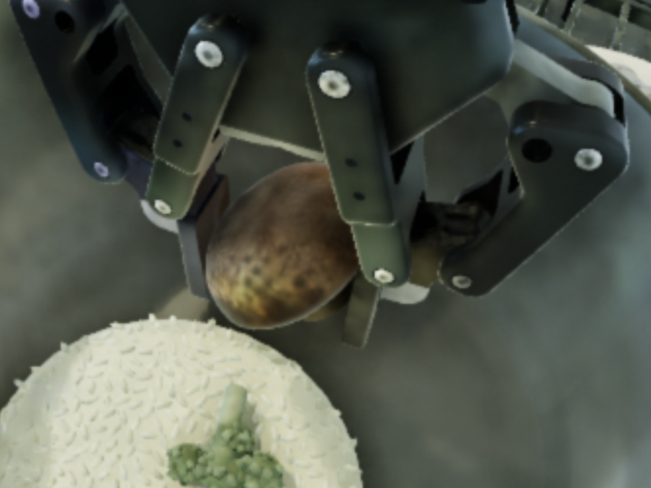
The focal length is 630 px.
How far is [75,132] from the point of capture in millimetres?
151

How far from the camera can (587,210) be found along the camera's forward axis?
0.159 metres

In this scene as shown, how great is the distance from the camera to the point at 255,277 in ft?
0.530

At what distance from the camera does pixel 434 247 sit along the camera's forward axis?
0.489 feet

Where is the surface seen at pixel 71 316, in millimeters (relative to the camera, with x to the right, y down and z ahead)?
(-88, 26, 205)

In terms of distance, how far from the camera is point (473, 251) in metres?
0.138

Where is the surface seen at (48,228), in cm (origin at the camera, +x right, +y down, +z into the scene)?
(-9.6, -0.3, 20.5)

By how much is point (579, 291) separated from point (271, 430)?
3.74 inches

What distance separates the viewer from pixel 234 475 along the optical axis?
5.85 inches

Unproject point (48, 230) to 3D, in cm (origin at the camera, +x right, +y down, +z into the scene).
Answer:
(-9.6, -0.3, 20.5)

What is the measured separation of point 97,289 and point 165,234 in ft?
0.110

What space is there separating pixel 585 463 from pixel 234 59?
138mm

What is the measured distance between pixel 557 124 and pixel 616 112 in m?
0.024

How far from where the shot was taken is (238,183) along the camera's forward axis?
235mm

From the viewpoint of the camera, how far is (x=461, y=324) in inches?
8.51

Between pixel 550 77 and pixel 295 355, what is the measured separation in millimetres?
127

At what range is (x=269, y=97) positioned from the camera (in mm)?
126
